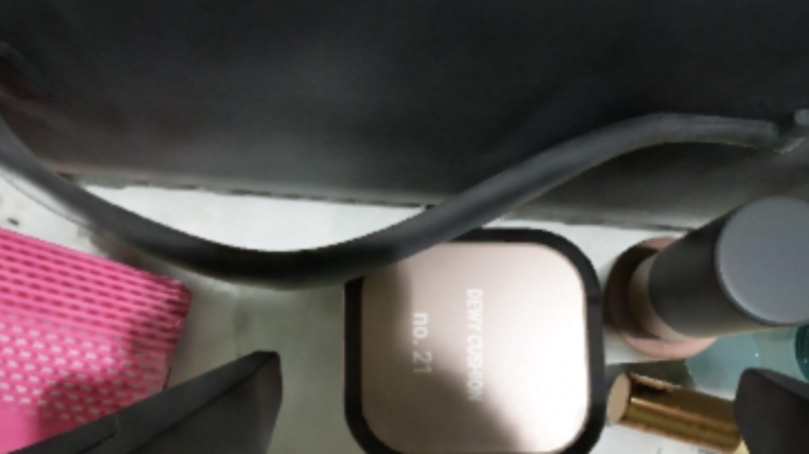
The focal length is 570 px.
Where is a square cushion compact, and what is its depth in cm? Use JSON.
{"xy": [494, 395], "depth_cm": 13.3}
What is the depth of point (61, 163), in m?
0.223
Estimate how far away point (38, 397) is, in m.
0.225
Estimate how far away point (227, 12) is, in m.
0.115
